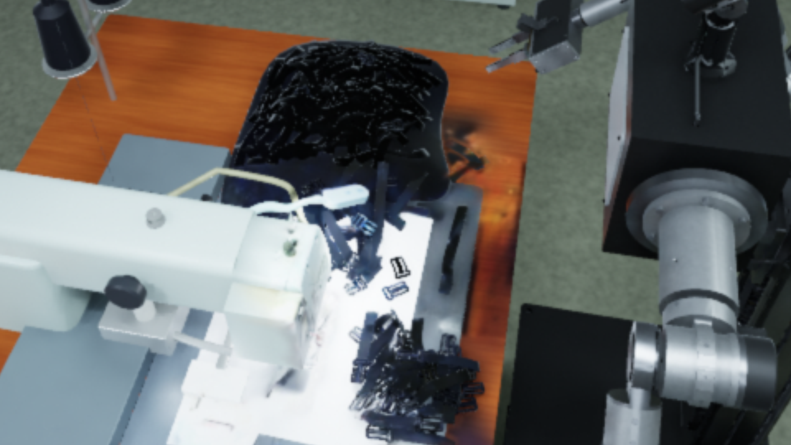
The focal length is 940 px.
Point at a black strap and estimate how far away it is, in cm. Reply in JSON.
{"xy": [417, 398], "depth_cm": 147.0}
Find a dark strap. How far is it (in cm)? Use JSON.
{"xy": [355, 274], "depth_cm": 163.6}
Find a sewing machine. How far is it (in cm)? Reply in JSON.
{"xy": [68, 371], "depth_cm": 151.0}
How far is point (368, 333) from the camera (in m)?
1.554
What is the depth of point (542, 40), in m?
1.626
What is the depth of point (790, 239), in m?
1.232
